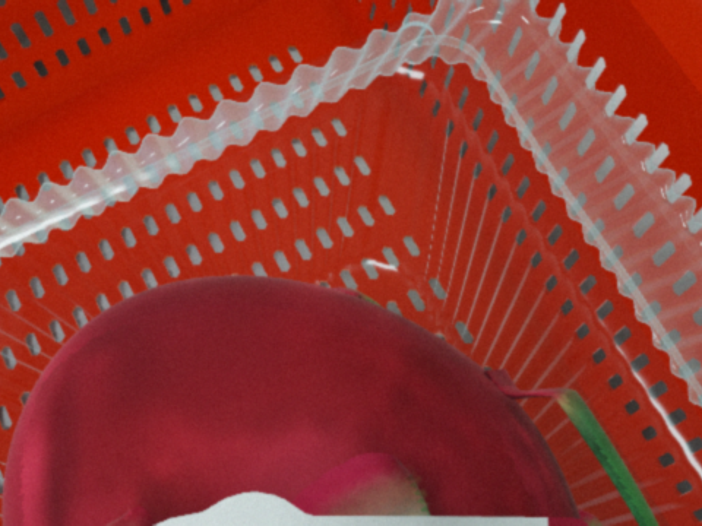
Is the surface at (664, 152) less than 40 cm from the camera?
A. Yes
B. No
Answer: A
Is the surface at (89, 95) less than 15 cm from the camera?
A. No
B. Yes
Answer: A
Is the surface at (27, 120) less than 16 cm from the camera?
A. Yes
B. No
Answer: B
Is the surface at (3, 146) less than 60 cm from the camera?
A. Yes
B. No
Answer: A
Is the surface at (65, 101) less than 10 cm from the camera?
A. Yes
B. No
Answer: B
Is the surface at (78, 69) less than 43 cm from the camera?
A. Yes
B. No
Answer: A
